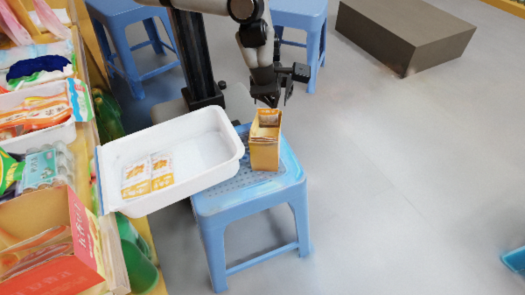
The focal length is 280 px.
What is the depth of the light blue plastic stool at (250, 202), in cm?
71.2
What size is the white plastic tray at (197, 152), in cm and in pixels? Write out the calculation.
Real size ≈ 33.6 cm
Edge pixels: (97, 189), (239, 138)
Apparent size = √((239 - 97)² + (189 - 138)²) = 151 px
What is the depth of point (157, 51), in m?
1.922
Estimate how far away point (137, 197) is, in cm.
69.3
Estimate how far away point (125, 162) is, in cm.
77.0
